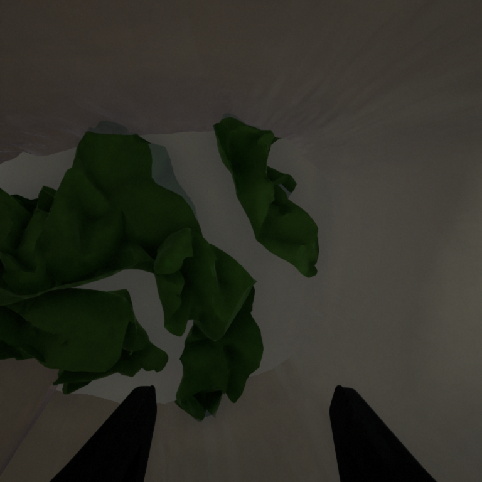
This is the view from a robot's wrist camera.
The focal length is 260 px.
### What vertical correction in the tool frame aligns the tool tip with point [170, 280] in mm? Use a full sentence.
For the arm to point straight at point [170, 280], its up/down shift in the gripper's own frame is 40mm up.

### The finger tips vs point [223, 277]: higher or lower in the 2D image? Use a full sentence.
In the 2D image, the finger tips appear lower than point [223, 277].

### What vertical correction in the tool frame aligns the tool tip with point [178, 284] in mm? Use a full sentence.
For the arm to point straight at point [178, 284], its up/down shift in the gripper's own frame is 39mm up.

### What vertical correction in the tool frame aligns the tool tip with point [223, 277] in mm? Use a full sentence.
For the arm to point straight at point [223, 277], its up/down shift in the gripper's own frame is 32mm up.

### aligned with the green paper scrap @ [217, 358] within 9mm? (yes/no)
No

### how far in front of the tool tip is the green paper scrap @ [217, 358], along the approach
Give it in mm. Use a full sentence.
Ignoring sideways offset, the green paper scrap @ [217, 358] is ahead of the fingertips along the approach axis by 36mm.

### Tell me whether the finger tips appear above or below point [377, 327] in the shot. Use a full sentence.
The finger tips appear below point [377, 327] in the shot.

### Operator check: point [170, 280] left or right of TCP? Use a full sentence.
Horizontally, point [170, 280] is offset from the gripper to the left.

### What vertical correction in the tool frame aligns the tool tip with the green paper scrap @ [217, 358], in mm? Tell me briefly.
Shift 17mm down.

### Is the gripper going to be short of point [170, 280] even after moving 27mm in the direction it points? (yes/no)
No

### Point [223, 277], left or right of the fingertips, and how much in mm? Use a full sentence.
Measured left/right from the fingertips, point [223, 277] sits 6mm to the left.

